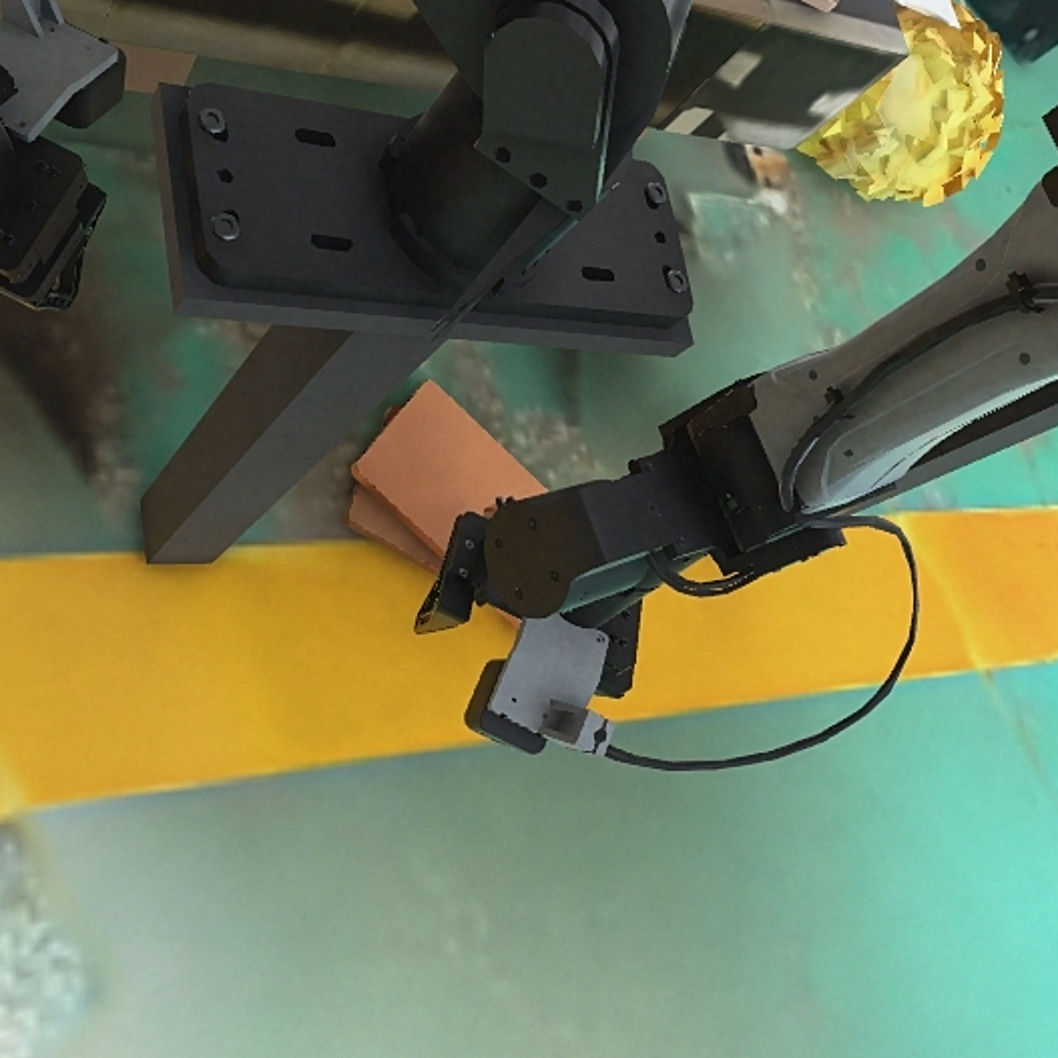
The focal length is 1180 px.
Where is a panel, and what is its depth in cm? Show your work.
Location: (362, 520)
Edge pixels: (349, 500), (424, 570)
Span in pixels = √((424 − 349)² + (570 − 500)²) = 103 px
Physical span ≈ 7.2 cm
Depth = focal length × physical span / span in pixels = 1180 × 7.2 / 103 = 82.5 cm
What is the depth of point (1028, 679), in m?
1.061
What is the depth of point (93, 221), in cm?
58.3
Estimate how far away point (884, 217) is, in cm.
116.8
